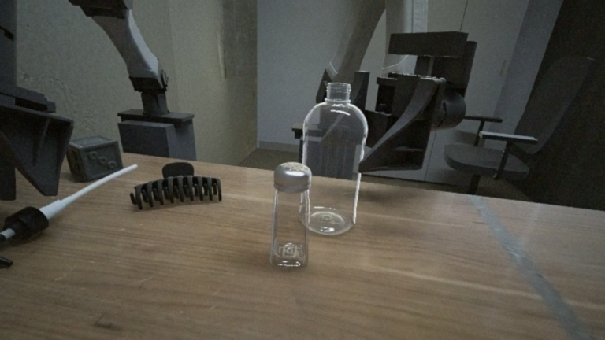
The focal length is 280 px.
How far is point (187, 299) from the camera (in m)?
0.234
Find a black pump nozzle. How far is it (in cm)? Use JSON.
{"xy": [37, 220], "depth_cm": 29.0}
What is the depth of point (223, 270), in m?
0.267
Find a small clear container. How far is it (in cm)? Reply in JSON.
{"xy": [289, 246], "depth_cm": 26.4}
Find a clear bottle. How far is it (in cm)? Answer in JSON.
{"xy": [330, 153], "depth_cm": 28.5}
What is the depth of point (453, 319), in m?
0.229
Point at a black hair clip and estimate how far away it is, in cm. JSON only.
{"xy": [172, 179], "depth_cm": 38.3}
